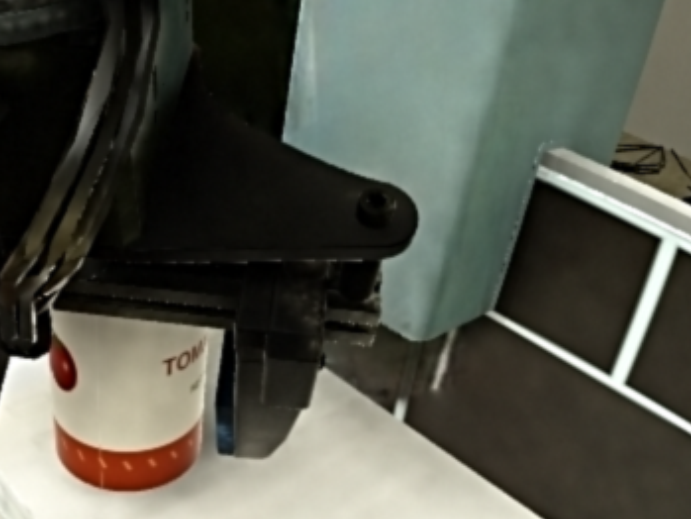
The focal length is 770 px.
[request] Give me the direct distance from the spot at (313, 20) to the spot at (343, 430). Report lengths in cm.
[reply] Roughly 11.9 centimeters.
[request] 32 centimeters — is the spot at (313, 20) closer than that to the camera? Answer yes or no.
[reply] Yes.
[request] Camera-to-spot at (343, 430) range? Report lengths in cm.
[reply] Roughly 22.7 centimeters.
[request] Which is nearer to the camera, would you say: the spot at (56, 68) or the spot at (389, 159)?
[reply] The spot at (56, 68).
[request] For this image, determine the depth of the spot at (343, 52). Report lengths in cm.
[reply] Roughly 17.2 centimeters.
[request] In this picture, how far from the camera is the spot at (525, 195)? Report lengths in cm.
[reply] Roughly 18.2 centimeters.
